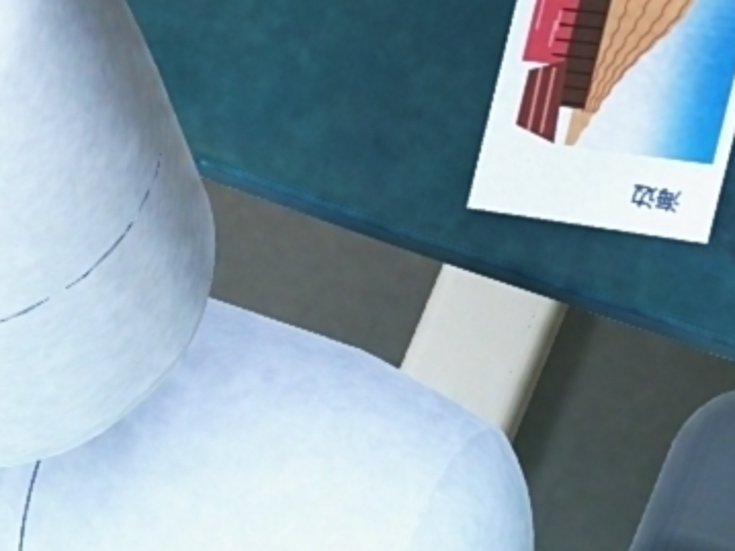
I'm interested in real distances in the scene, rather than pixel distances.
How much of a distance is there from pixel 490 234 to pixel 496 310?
750mm

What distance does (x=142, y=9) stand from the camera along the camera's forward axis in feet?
5.812

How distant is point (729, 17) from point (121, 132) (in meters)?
0.626

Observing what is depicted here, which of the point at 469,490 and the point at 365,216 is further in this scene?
the point at 365,216

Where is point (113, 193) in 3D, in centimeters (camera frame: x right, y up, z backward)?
(-6.3, 2.0, -112.9)

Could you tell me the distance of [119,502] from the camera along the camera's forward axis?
127.3cm

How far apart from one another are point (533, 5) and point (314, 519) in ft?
1.673

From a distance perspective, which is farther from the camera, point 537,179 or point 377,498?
point 537,179

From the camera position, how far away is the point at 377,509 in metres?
1.258

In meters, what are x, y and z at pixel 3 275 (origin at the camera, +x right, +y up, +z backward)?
(-0.089, 0.000, -1.120)

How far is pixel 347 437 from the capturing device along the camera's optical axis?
1.268m

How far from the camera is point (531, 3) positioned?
173.4 centimetres

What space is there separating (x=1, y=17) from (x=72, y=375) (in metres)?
0.134

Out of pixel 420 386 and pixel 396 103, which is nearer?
pixel 420 386

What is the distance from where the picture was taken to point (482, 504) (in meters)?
1.272

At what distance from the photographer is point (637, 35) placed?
172.0cm

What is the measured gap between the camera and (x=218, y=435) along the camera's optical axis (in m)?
1.270
